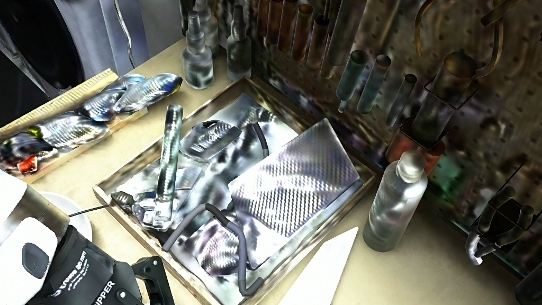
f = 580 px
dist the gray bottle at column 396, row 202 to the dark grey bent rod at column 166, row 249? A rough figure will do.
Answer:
27 cm.
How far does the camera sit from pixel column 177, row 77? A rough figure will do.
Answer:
82 cm.
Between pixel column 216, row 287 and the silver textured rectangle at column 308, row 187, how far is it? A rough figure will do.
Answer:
16 cm.
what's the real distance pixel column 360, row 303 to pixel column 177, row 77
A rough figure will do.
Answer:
39 cm.
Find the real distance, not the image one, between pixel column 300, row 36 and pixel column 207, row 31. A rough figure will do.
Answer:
18 cm.
